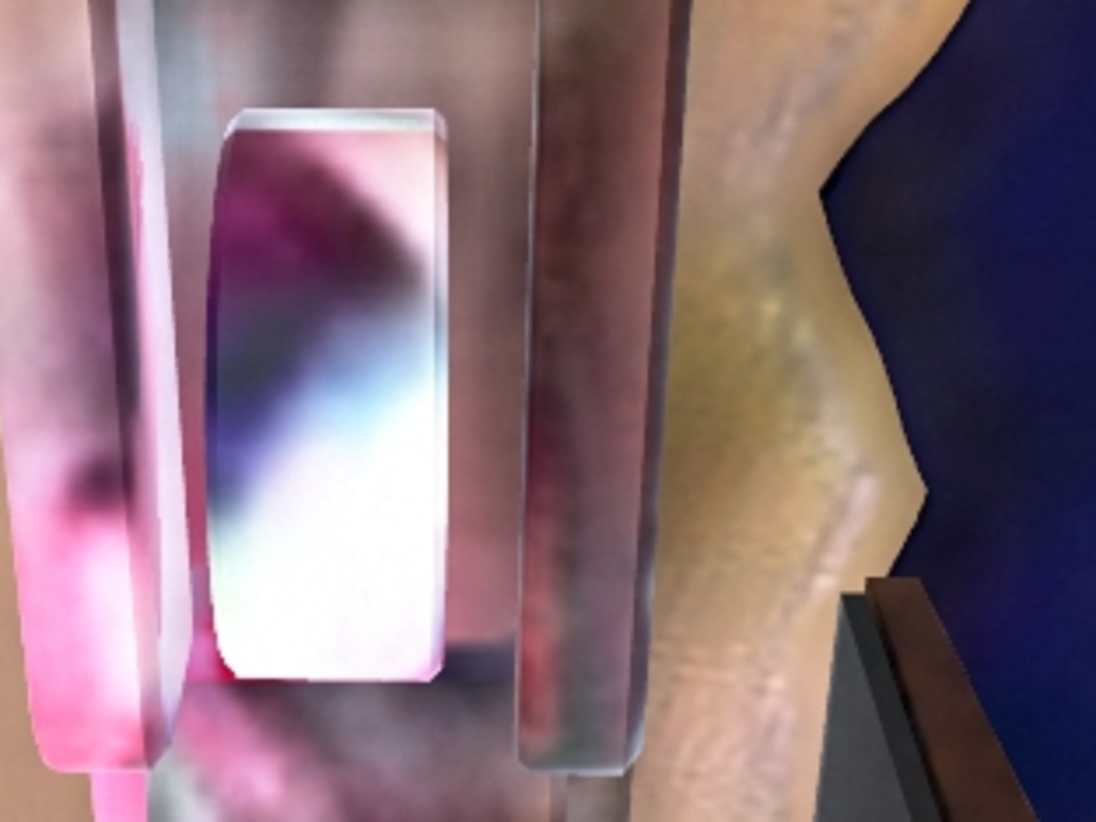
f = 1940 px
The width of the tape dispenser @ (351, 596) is 0.02 m.
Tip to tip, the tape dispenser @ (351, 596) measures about 0.05 m.
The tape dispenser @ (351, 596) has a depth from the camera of 0.15 m.
